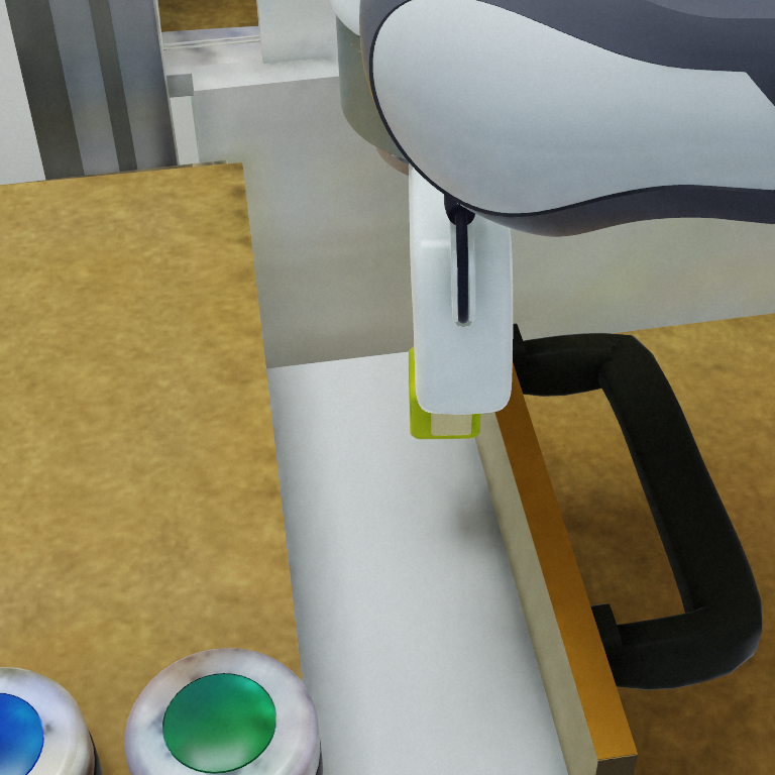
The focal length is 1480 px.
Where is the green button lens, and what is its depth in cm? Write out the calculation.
Pixel: (222, 729)
Opposite edges: (164, 724), (275, 724)
Span in pixels = 275 - 164 = 111 px
True span: about 3.9 cm
Distance = focal length * true span / span in pixels = 1480 * 3.9 / 111 = 52.0 cm
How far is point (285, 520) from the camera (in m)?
0.78
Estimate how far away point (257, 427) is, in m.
0.68
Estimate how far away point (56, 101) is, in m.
0.80
